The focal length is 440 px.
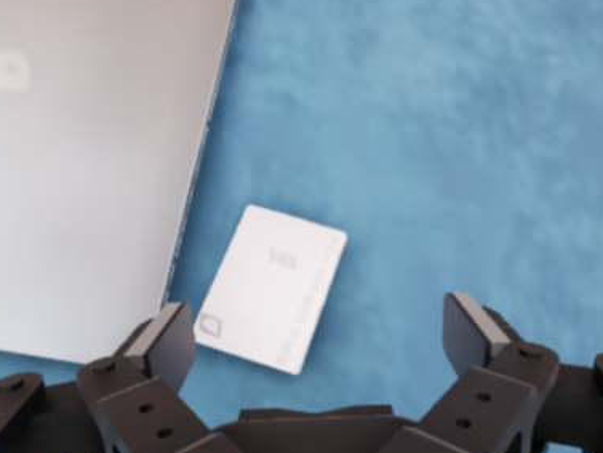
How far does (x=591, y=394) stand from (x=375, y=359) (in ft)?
0.448

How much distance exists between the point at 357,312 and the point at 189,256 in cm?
9.5

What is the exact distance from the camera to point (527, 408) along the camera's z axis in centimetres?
7.8

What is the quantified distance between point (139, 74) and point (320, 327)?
0.567 feet

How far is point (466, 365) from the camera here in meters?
0.123

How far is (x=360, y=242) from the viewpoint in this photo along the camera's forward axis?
0.783 feet

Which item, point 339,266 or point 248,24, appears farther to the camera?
point 248,24

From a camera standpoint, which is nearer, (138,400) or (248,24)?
(138,400)

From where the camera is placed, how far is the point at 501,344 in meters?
0.107

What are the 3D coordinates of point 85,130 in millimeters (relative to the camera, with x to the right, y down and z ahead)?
(-117, -51, 245)

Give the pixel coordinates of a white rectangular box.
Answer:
(251, 319)

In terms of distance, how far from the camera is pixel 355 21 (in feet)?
0.913

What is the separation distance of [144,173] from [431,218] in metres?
0.157

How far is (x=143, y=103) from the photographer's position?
0.817 ft

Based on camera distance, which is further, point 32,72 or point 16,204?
point 32,72

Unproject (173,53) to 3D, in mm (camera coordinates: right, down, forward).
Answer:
(-72, -98, 257)

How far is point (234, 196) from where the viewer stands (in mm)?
247

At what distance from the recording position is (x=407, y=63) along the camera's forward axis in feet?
0.884
